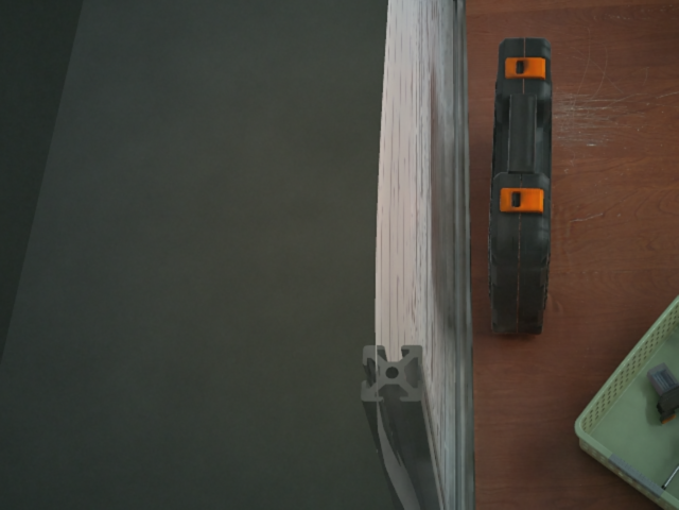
(1) What's the range from the camera to the black tool case at pixel [516, 137]? [meters] A rough figure will do.
Solution: 1.5 m.
(2) Let me know the depth of point [479, 168]. [meters] A rough figure will do.
Solution: 1.8 m.
(3) Distance of point [578, 392] from the lens? [meters] A rough figure will do.
Solution: 1.6 m.
(4) Point [390, 253] and point [602, 326]: which one is nearer to the camera?
Solution: Point [390, 253].
(5) Compute the depth of point [447, 417] in camera coordinates. [meters] A rough figure will do.
Solution: 1.6 m.
(6) So how far away from us is point [433, 488] in this picture? [meters] A rough figure will do.
Solution: 0.7 m.
(7) Give me the range from the camera to point [591, 217]. [meters] A rough figure will do.
Solution: 1.7 m.
(8) Let me check the distance from the black tool case at pixel [516, 137] to point [390, 253]. [meters] A rough figure will do.
Solution: 0.8 m.
